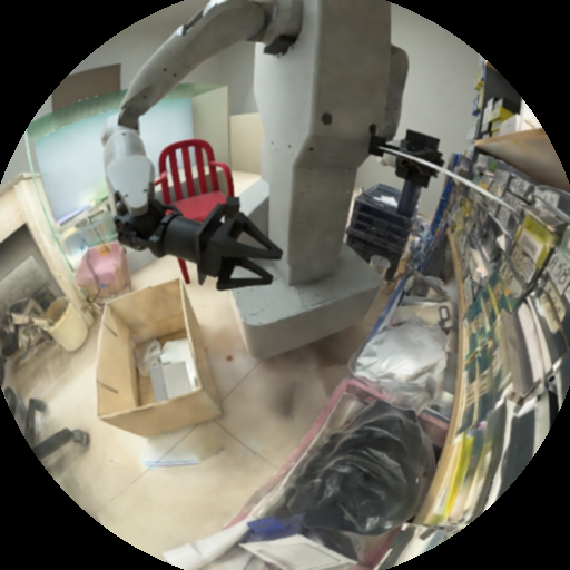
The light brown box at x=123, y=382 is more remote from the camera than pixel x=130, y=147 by 6.6 inches.
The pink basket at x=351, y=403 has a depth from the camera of 13.7 inches.
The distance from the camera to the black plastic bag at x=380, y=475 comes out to 5.8 inches.
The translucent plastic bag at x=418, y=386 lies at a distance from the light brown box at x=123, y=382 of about 29.6 inches.
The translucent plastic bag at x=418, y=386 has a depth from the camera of 12.4 inches.
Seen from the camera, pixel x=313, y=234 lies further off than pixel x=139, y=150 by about 9.8 inches.
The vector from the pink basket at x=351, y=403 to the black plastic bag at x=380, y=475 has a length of 7.9 inches.
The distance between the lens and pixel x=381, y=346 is 15.4 inches.
